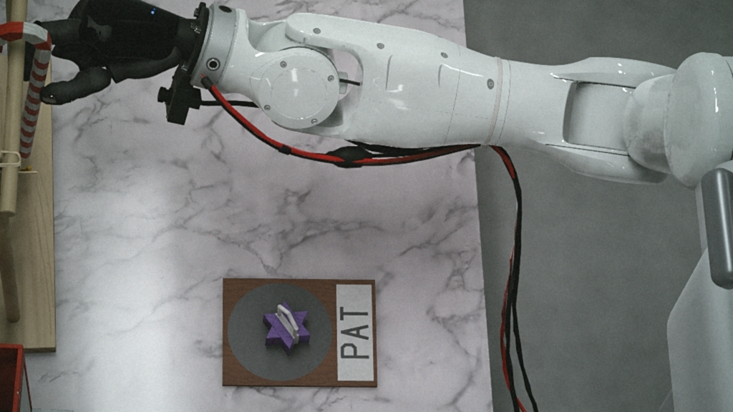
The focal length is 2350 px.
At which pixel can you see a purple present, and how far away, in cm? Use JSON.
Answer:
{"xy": [286, 334], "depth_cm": 235.7}

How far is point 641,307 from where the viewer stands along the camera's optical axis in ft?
10.612

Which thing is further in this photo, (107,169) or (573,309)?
(573,309)

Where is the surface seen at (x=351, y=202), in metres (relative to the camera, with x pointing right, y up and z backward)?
(-0.016, 0.004, -2.451)

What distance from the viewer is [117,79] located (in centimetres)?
216.2

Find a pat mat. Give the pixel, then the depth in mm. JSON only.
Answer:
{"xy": [333, 346], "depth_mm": 2380}

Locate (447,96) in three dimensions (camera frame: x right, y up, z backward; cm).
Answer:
(7.5, 10.2, -218.4)

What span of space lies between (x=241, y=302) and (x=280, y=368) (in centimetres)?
8.1

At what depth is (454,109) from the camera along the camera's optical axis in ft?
7.183

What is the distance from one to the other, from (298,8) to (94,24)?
446 mm

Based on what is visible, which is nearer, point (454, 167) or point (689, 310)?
point (689, 310)

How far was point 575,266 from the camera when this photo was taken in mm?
3252

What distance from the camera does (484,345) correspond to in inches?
94.42

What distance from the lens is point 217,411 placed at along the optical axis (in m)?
2.346

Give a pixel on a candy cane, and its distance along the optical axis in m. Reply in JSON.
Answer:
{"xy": [38, 72], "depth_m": 2.120}

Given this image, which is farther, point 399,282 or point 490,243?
point 490,243

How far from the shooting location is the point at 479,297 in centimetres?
242.0

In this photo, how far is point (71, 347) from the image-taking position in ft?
7.746

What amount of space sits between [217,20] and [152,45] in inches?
2.54

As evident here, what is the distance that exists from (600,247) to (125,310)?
105.3 cm
